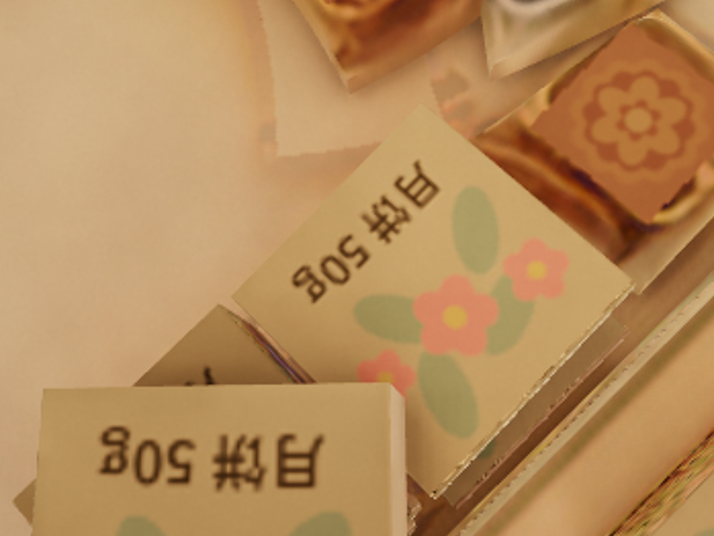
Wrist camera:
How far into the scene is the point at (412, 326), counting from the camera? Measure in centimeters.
25.7 centimeters
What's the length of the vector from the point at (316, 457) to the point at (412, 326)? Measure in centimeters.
6.8 centimeters
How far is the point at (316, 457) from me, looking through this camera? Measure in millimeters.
200 millimeters
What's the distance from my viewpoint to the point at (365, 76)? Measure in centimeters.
38.1 centimeters
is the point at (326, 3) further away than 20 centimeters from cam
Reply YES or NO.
YES
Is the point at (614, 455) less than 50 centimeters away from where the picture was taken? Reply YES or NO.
YES
